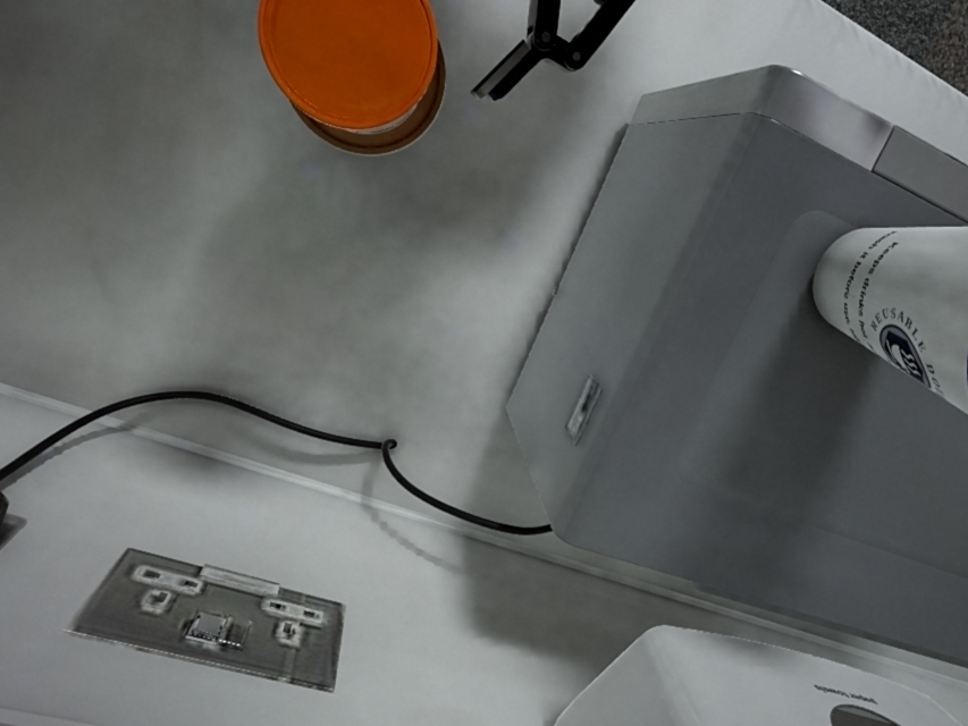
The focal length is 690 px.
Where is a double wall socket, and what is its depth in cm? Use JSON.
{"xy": [263, 627], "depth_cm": 43.4}
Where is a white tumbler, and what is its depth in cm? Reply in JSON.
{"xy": [898, 276], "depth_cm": 31.6}
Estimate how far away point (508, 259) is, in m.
0.611
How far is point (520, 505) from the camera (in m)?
0.681
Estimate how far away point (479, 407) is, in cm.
64.4
